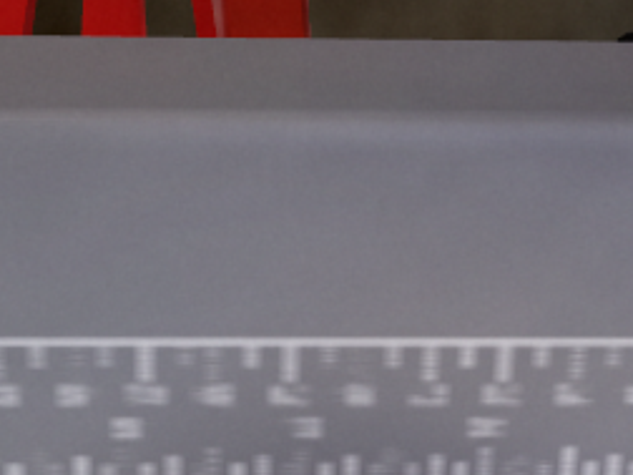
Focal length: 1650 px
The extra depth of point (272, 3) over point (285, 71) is 135 millimeters.
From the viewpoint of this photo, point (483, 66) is 243 millimeters away.
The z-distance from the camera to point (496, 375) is 234 millimeters.
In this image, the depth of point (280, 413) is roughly 234 millimeters.
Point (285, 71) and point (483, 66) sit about 29 millimeters from each other.
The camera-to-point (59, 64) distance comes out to 239 millimeters.
